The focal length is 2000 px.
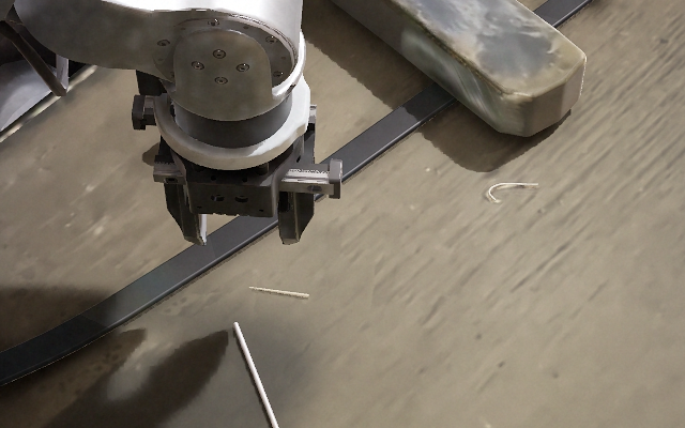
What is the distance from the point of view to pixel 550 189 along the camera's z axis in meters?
1.01

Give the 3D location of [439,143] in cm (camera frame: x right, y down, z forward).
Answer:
(4.9, -3.6, 102.3)

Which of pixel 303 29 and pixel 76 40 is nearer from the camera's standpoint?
pixel 76 40

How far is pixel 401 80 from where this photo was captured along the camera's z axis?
1048 millimetres

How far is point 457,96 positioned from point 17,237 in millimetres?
235

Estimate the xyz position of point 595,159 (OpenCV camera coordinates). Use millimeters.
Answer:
(129, -27, 1018)

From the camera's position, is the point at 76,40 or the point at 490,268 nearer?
the point at 76,40

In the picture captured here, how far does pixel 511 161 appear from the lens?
1.02m

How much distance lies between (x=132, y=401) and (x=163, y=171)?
5.28 inches

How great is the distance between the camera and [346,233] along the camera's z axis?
98.7cm

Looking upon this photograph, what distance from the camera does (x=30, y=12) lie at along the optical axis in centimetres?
74.5

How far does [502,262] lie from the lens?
0.98m

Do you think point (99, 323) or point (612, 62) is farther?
point (612, 62)

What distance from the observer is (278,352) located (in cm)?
94.5

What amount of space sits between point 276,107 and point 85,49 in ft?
0.29

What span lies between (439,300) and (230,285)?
0.10m

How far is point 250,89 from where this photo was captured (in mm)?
770
